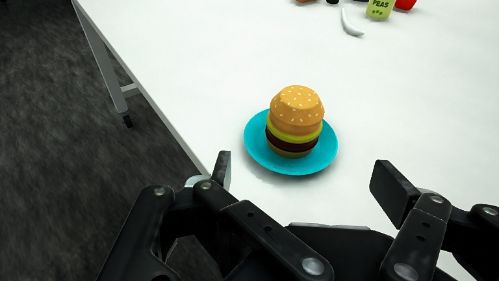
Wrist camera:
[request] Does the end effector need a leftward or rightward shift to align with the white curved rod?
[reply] right
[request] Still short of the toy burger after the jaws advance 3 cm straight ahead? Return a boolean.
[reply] true
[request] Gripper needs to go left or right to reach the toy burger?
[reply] right
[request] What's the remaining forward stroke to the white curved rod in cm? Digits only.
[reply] 35.8
